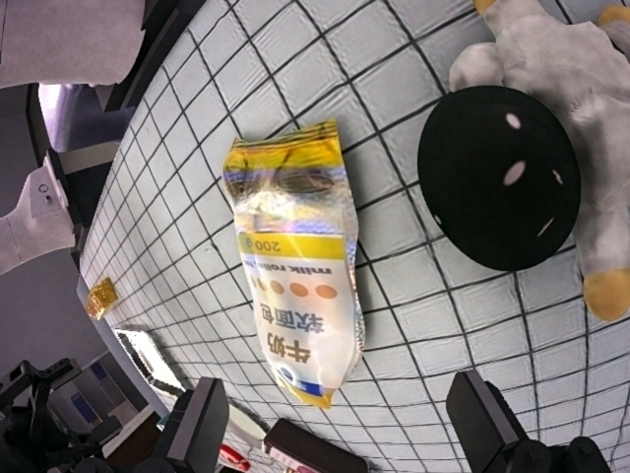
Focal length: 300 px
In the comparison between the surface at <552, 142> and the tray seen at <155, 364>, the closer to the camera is the surface at <552, 142>.
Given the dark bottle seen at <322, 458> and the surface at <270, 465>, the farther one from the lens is the surface at <270, 465>.
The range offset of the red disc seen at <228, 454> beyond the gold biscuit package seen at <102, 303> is 79 millimetres.
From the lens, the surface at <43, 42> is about 131 millimetres away.
